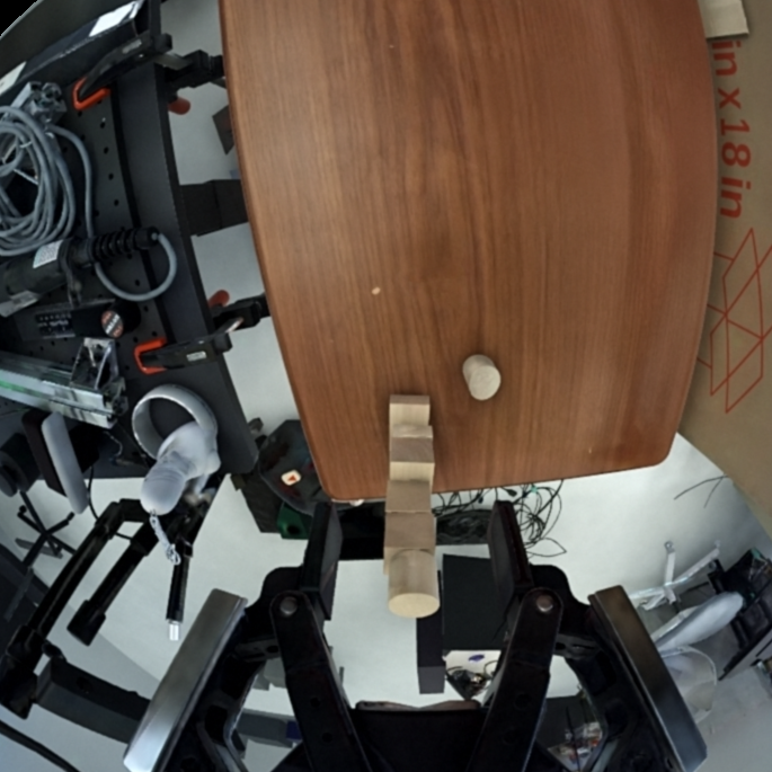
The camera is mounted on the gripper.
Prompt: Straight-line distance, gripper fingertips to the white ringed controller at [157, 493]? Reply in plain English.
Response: The white ringed controller at [157, 493] lies roughly 0.252m from the fingertips.

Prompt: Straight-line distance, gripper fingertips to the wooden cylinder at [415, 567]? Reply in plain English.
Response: The wooden cylinder at [415, 567] lies roughly 0.079m from the fingertips.

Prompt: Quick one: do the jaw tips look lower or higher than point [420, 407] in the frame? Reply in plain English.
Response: The jaw tips are lower in the frame.

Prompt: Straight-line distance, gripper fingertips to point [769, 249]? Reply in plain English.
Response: Point [769, 249] lies roughly 0.316m from the fingertips.

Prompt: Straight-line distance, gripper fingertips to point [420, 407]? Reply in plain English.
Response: Point [420, 407] lies roughly 0.148m from the fingertips.

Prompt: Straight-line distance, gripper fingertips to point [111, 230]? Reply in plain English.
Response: Point [111, 230] lies roughly 0.339m from the fingertips.

